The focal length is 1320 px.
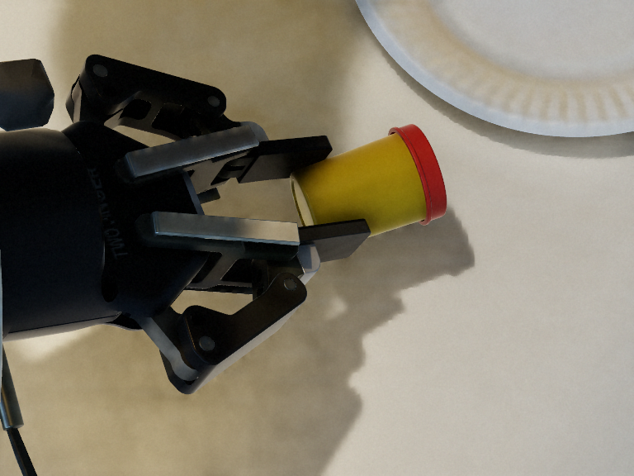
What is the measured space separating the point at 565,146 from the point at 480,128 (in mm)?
40

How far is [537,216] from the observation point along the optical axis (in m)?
0.60

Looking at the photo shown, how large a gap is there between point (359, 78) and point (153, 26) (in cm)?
10.6

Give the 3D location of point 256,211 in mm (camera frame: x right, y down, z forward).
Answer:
(-28, -12, 608)

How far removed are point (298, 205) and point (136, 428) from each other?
0.12 m

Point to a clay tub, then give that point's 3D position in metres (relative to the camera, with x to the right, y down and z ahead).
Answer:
[372,196], at (0.023, -0.017, 0.542)

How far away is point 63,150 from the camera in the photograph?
457 mm

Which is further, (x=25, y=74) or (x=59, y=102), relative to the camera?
(x=59, y=102)

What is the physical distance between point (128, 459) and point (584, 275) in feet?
0.71

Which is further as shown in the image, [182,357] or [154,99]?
[154,99]

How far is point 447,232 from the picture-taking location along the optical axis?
600 millimetres

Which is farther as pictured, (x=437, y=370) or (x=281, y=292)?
(x=437, y=370)

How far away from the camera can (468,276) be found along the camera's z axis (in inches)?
23.29

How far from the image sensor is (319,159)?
557mm

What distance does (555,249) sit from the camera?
23.41 inches

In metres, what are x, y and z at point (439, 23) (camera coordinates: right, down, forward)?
(0.060, -0.104, 0.639)

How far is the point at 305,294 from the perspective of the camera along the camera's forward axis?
0.50 metres

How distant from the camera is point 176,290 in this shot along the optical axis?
48.1 centimetres
